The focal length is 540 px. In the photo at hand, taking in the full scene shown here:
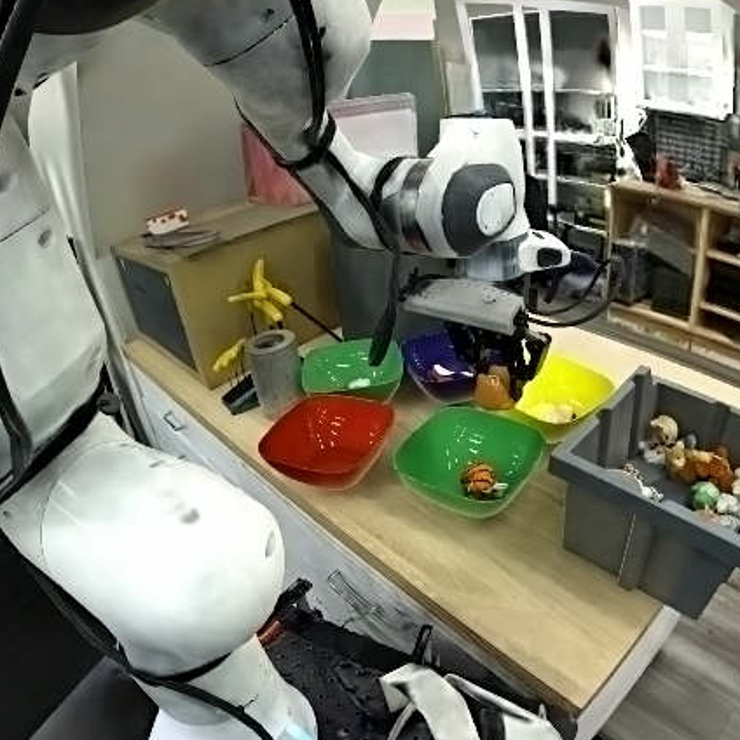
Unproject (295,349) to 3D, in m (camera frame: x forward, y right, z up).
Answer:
(1.033, -0.142, 0.040)

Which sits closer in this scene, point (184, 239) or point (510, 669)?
point (510, 669)

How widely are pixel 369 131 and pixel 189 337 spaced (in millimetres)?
716

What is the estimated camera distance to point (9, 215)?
0.19 metres

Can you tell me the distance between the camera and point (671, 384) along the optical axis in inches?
31.39

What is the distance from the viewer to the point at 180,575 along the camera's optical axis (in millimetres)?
225

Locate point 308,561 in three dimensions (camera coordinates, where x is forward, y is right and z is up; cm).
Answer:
(97.4, -11.9, -36.1)

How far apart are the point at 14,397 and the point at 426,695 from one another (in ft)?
1.28

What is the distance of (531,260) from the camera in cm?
56.5

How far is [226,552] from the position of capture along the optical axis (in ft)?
0.79

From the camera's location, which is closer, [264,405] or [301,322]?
[264,405]

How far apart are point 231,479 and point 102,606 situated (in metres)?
1.01

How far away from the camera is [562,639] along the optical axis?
1.849ft

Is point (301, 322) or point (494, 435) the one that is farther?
point (301, 322)

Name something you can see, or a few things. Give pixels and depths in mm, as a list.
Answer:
- grey bin (643, 555): 563 mm
- red bowl (313, 444): 956 mm
- green bowl (440, 445): 870 mm

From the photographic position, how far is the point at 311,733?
0.45 meters

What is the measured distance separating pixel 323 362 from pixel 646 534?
2.487ft

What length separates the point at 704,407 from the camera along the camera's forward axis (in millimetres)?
755
